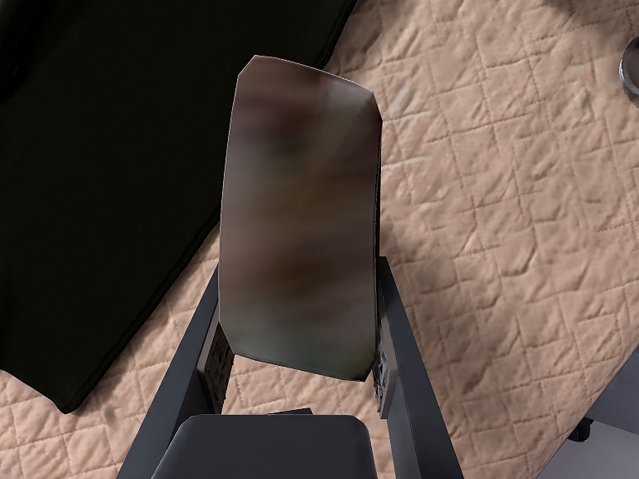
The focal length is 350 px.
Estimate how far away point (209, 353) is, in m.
0.092
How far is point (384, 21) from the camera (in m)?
0.244
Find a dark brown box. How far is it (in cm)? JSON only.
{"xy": [303, 197], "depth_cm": 10.0}
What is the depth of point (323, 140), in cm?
10.1
